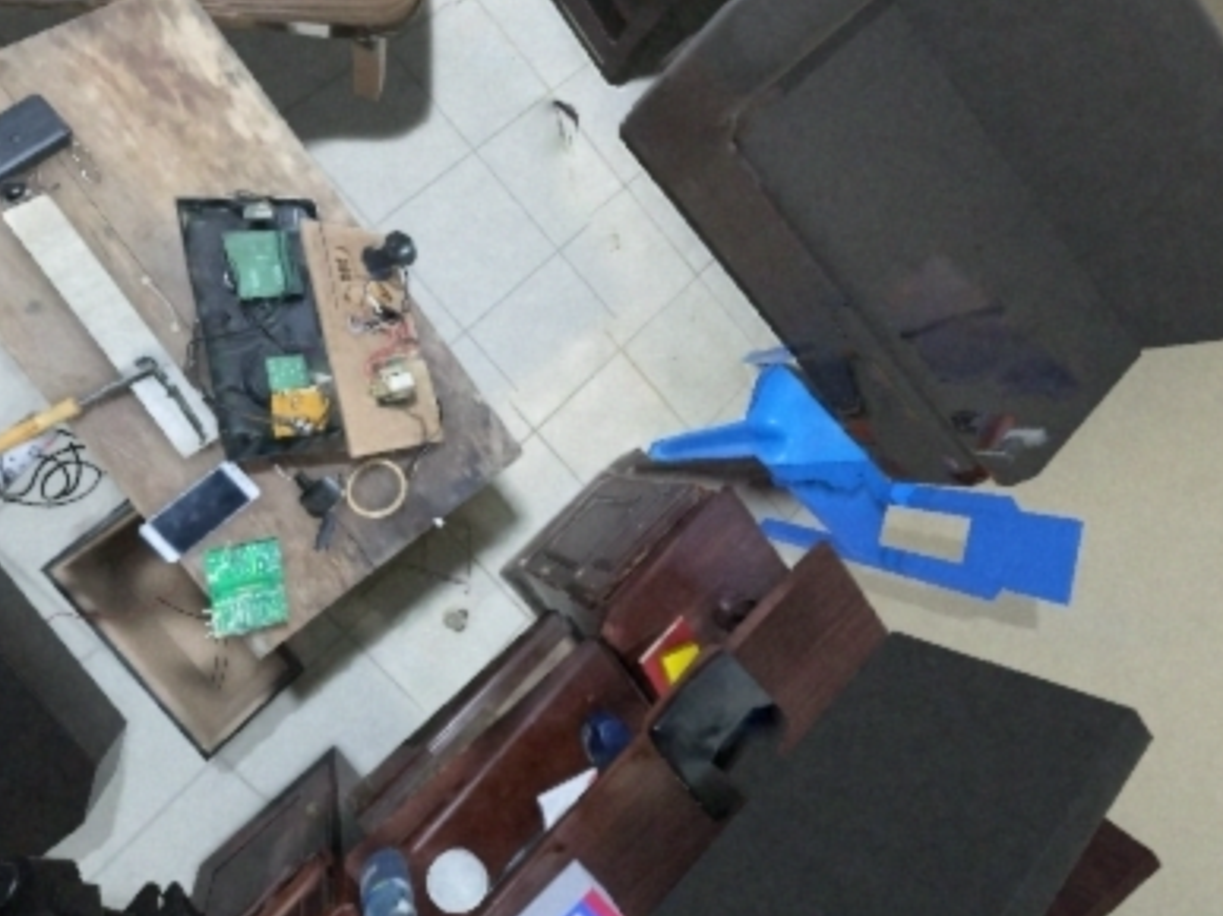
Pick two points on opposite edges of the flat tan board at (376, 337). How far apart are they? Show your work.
Physical size ≈ 35.1 cm
Edge pixels: (356, 227), (397, 448)
Size in pixels = √((397 − 356)² + (448 − 227)²) = 225 px
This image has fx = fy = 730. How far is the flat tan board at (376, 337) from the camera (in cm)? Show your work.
Distance from the camera = focal length × physical size / size in pixels = 730 × 35.1 / 225 = 113.9 cm
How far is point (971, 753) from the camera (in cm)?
75.8
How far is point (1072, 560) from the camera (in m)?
1.171
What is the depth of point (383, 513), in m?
1.113
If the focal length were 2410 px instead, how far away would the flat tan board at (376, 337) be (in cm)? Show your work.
Distance from the camera = focal length × physical size / size in pixels = 2410 × 35.1 / 225 = 376.0 cm
